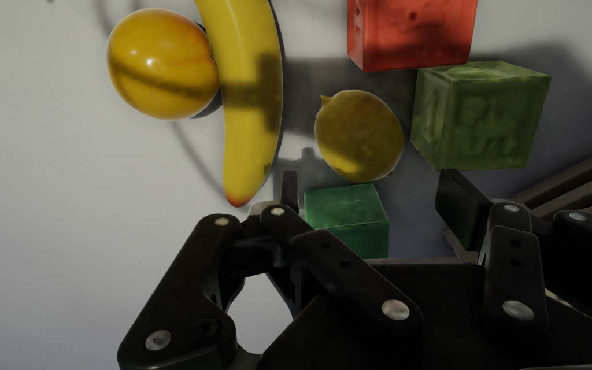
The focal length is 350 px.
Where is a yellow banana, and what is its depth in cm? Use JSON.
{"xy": [261, 104], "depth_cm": 20.2}
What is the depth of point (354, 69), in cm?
22.8
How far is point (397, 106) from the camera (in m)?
0.239
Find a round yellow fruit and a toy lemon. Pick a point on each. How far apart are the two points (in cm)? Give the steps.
Round yellow fruit: pixel (156, 81), depth ~ 17.8 cm
Toy lemon: pixel (372, 144), depth ~ 19.8 cm
Difference in the image plane ~ 11.9 cm
Depth difference = 19.8 - 17.8 = 2.0 cm
Distance = sqrt(difference in the image plane**2 + depth difference**2) = sqrt(11.9**2 + 2.0**2) = 12.1 cm
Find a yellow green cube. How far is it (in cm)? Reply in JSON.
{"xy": [505, 111], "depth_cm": 19.1}
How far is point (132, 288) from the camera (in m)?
0.318
